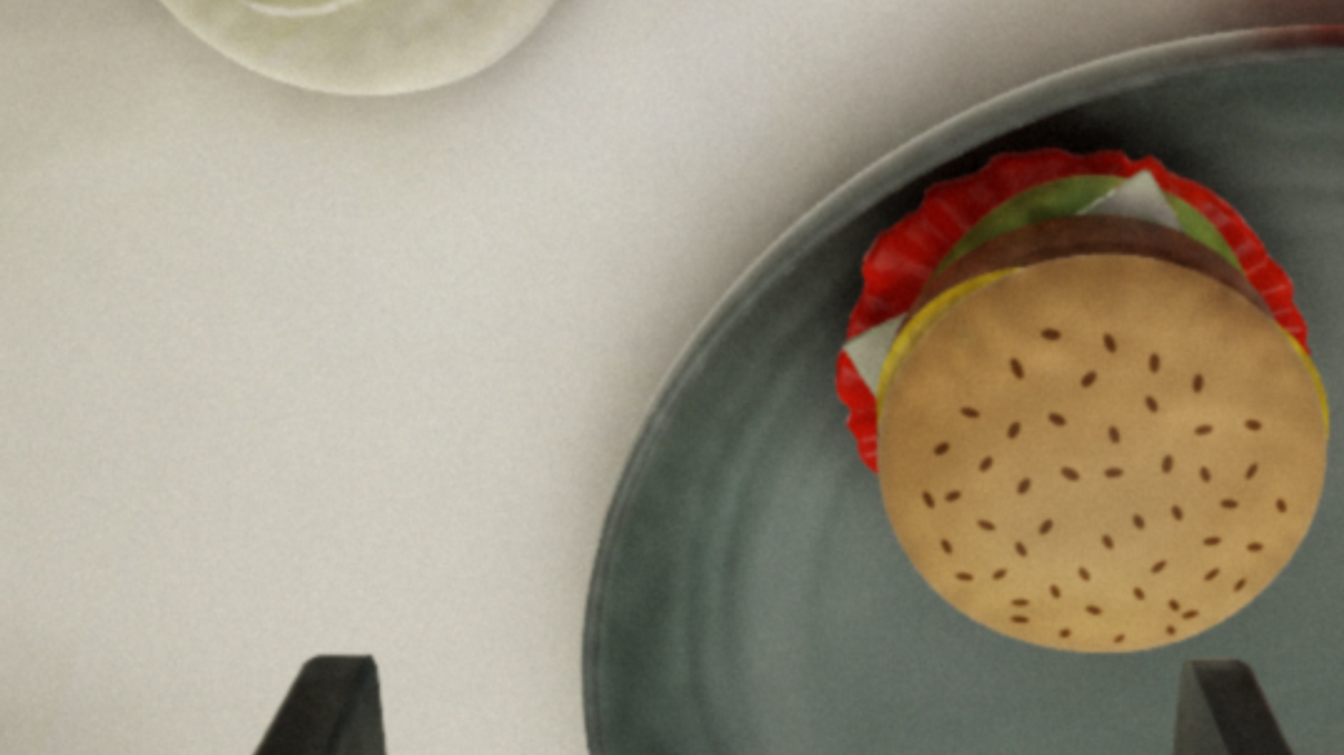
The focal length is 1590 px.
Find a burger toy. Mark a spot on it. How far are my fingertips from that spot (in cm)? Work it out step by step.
Where the fingertips would meet: pixel (779, 666), depth ≈ 18.5 cm
Burger toy: pixel (1130, 501), depth ≈ 22.9 cm
Forward = object depth - fingertip depth = 22.9 - 18.5 = 4.4 cm
Right of the fingertips ≈ 5.0 cm
Down from the fingertips ≈ -1.5 cm
Distance = sqrt(forward^2 + right^2 + down^2) = sqrt(4.4^2 + 5.0^2 + (-1.5)^2) = 6.8 cm
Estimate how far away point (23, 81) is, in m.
0.292
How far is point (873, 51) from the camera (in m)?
0.278
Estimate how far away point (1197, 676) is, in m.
0.163
